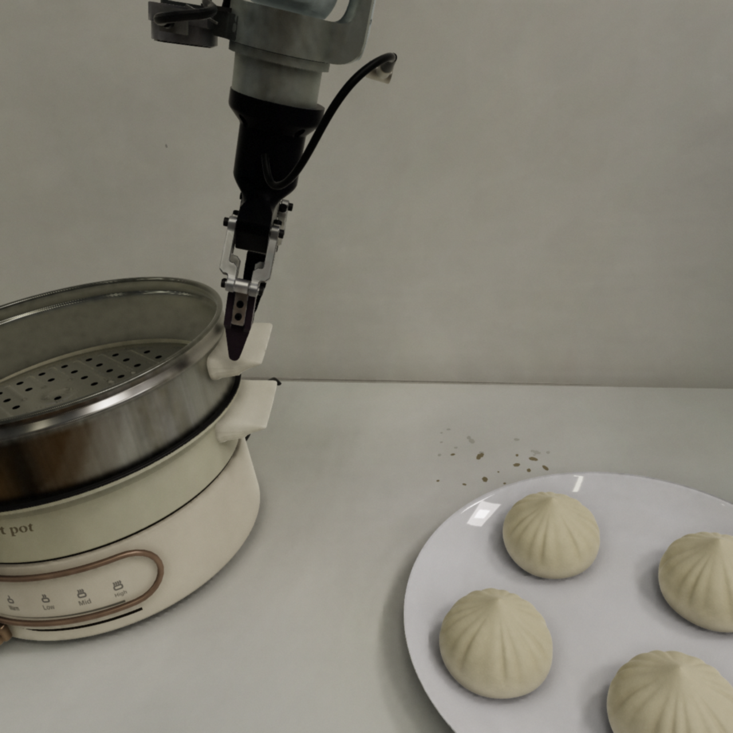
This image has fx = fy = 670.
From the lens, the steamed baozi at 488,630 is about 17.5 in away.
Of the silver steamer at 122,409 and point 670,355, the camera is closer to the silver steamer at 122,409.
The real-world distance between the steamed baozi at 488,630 and the cream electric cooker at 164,480 is approximately 10.5 in.
